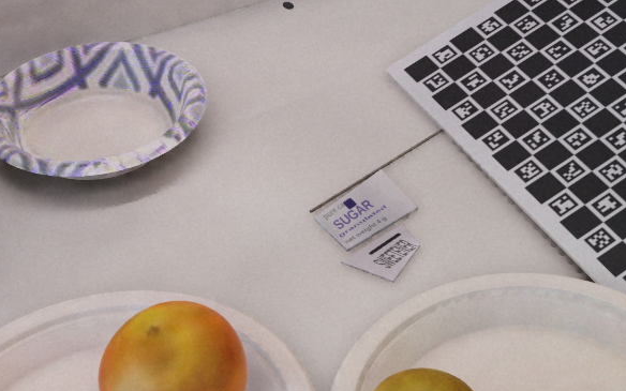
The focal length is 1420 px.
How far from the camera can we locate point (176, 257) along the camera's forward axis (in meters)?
0.890

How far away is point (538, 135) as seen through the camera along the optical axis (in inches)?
36.86

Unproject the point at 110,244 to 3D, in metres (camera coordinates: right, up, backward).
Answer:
(-0.127, -0.031, -0.902)

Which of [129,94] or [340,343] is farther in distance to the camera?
[129,94]

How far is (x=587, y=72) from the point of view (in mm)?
960

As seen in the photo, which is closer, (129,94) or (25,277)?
(25,277)

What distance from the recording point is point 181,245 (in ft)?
2.947

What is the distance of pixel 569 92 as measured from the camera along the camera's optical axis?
37.53 inches

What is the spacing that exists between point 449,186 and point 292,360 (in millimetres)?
201

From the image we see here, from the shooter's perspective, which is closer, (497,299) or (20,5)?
(497,299)

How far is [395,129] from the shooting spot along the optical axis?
3.219ft

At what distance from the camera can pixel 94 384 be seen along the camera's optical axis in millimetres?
805

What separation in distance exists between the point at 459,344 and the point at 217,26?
1.249 feet

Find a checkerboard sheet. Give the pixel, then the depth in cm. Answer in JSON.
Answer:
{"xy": [531, 77], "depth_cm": 97.5}

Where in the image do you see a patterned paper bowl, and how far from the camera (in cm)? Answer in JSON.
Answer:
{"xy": [121, 120], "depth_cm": 100.0}

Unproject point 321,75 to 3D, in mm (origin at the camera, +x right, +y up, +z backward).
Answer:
(6, 88, -1034)

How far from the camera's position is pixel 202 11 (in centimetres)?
109.2

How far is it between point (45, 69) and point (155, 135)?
9.4 cm

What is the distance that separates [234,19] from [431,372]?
1.487 feet
